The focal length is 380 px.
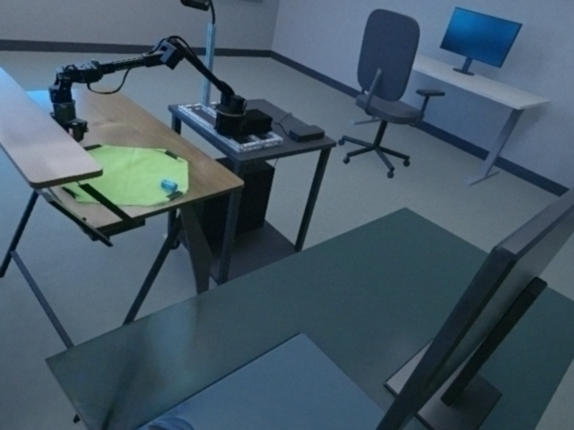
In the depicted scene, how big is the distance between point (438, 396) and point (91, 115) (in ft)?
4.038

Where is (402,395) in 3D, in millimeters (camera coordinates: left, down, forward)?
(-130, 203, 430)

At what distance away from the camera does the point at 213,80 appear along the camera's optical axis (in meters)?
1.154

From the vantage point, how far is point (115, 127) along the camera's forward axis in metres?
1.183

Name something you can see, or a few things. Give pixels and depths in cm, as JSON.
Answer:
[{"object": "power supply brick", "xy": [302, 133], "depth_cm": 139.1}]

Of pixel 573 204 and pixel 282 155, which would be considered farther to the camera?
pixel 282 155

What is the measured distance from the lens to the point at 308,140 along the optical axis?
1428 mm

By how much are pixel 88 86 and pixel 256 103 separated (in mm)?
819

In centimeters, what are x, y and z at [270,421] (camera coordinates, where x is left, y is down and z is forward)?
(2.6, 31.9, 59.0)

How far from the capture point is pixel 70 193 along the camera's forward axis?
0.855m

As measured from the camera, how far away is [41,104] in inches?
47.73

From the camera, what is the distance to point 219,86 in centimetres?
117.1

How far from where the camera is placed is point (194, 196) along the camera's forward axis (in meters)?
0.958

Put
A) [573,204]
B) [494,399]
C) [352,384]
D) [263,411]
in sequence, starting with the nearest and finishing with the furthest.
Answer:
[573,204]
[263,411]
[352,384]
[494,399]

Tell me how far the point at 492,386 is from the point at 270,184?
1202 mm

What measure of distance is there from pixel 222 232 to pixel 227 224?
0.351 m

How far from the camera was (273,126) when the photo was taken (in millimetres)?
1486

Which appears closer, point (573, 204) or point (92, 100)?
point (573, 204)
